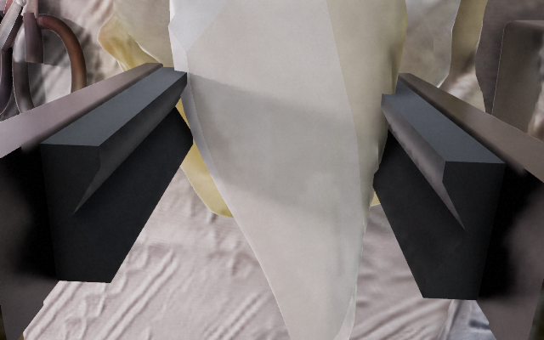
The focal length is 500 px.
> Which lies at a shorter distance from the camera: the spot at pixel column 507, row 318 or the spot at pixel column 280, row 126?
The spot at pixel column 507, row 318.
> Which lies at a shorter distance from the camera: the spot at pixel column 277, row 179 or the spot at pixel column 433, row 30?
The spot at pixel column 277, row 179.
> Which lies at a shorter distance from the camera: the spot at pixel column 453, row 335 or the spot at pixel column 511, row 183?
The spot at pixel column 511, row 183.
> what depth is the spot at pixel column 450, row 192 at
~63 mm.
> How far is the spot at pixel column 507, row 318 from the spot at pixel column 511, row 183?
~16 mm.
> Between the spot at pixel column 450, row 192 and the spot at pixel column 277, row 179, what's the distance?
~56 mm.
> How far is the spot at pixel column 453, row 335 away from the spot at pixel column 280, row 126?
~167 mm.
